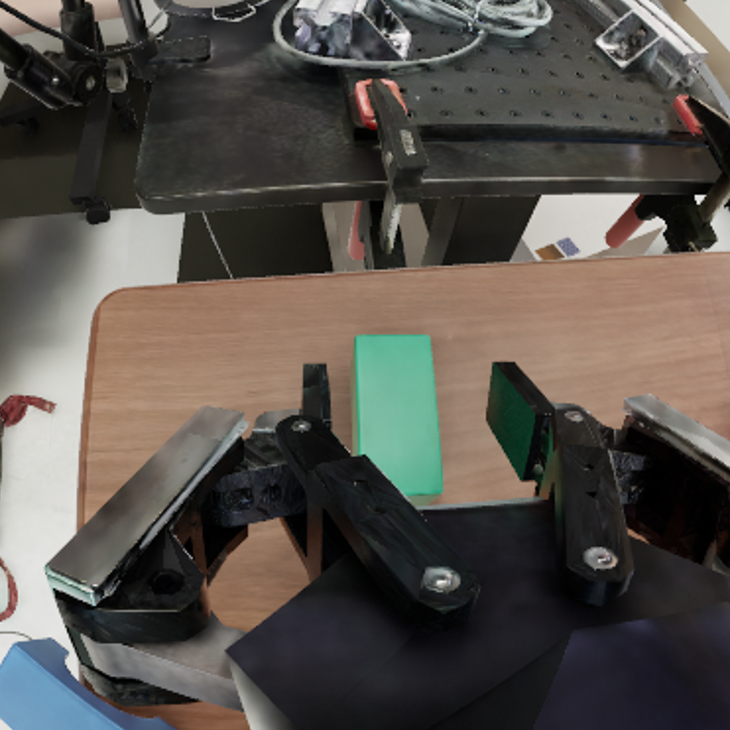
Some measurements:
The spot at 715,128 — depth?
Approximately 32.8 centimetres.
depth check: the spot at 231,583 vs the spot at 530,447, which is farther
The spot at 231,583.
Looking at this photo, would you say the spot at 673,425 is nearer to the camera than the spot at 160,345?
Yep.
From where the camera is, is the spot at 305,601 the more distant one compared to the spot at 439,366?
Nope.
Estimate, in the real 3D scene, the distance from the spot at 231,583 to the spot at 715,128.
Approximately 43.1 centimetres.
